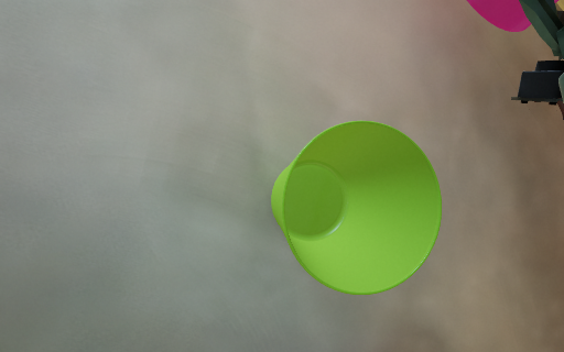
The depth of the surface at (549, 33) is 16.2 centimetres.
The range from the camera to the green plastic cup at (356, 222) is 21.4 centimetres.
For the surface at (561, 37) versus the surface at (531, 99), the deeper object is the surface at (531, 99).
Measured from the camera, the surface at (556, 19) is 16.9 centimetres away.
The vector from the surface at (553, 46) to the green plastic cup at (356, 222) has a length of 14.0 centimetres.
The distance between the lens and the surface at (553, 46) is 16.5 centimetres.
